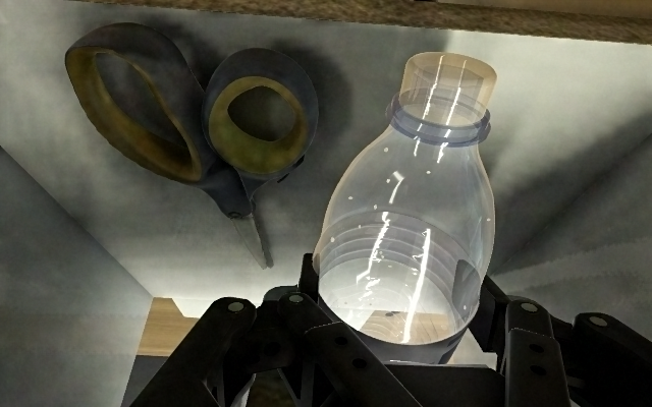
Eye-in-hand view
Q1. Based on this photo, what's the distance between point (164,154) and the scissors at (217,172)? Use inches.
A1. 0.9 in

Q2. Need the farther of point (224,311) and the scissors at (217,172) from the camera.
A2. The scissors at (217,172)

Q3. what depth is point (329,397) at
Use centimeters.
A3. 8.9 cm

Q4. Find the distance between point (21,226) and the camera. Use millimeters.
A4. 193 mm

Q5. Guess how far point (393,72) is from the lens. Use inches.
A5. 5.2 in

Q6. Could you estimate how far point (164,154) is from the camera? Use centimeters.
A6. 15.9 cm

